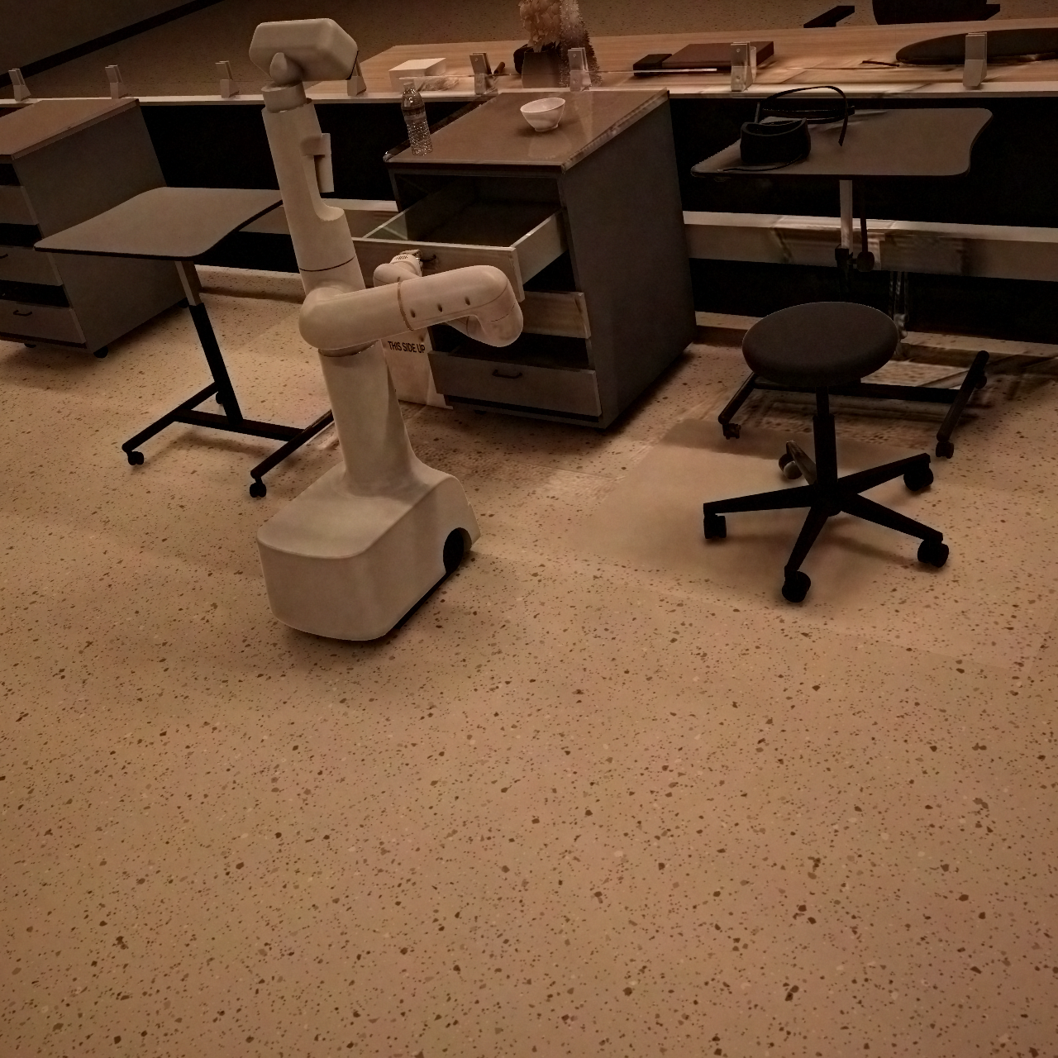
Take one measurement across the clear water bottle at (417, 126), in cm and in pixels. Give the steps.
Actual span ~ 20.1 cm
Opposite edges: (407, 82), (424, 155)
Span in pixels = sqrt((424 - 407)**2 + (155 - 82)**2) = 75 px
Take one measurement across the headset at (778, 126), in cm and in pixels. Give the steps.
Actual span ~ 27.9 cm
Opposite edges: (740, 131), (847, 118)
Span in pixels = sqrt((847 - 740)**2 + (131 - 118)**2) = 108 px
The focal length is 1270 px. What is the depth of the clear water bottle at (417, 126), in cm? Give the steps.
Depth = focal length * actual span / span in pixels = 1270 * 20.1 / 75 = 340.4 cm
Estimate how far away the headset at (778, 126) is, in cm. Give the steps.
Depth = focal length * actual span / span in pixels = 1270 * 27.9 / 108 = 328.1 cm
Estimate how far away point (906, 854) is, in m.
2.369
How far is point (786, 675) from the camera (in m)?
2.837
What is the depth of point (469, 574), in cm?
339.1
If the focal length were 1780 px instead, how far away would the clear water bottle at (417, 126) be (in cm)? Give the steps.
Depth = focal length * actual span / span in pixels = 1780 * 20.1 / 75 = 477.0 cm
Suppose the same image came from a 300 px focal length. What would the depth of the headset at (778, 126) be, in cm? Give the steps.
Depth = focal length * actual span / span in pixels = 300 * 27.9 / 108 = 77.5 cm
